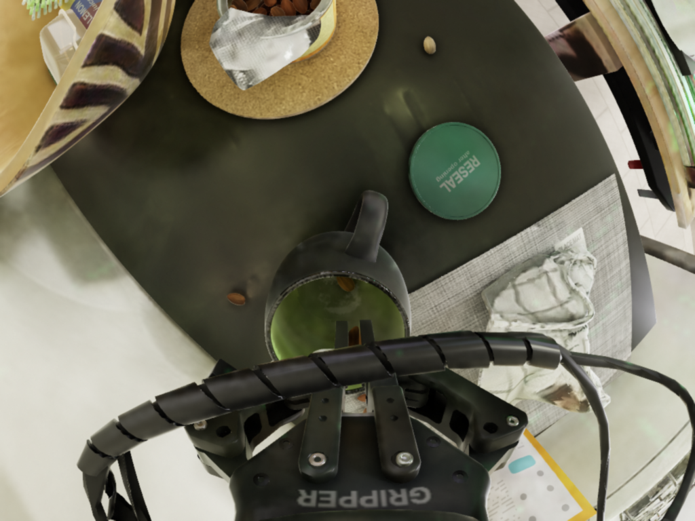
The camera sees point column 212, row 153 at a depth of 0.249 m.
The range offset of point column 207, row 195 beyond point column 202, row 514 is 0.090 m.
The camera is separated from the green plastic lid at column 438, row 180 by 0.252 m.
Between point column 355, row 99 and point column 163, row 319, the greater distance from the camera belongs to point column 163, row 319.
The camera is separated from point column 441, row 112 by 0.242 m.
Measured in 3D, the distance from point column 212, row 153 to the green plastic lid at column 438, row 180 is 0.202 m.
